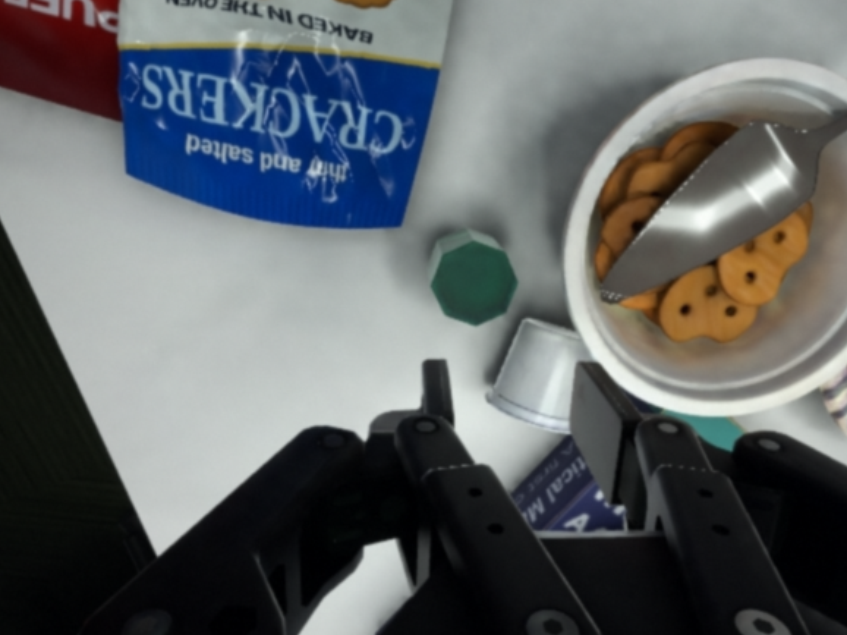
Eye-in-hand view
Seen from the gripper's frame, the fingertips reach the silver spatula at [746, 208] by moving 12.5 cm to the right, 3.5 cm up and 11.0 cm forward.
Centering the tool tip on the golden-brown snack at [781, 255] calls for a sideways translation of 15.1 cm to the right.
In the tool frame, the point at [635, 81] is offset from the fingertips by 8.3 cm to the right, 9.2 cm up and 14.9 cm forward.
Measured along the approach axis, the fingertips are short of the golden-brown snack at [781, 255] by 12.0 cm.
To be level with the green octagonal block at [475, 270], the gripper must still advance 10.8 cm.
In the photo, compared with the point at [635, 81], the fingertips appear lower.
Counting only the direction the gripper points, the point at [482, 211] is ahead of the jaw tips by 14.8 cm.
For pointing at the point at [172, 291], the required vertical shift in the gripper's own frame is down.
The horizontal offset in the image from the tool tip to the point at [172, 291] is 14.8 cm to the left.
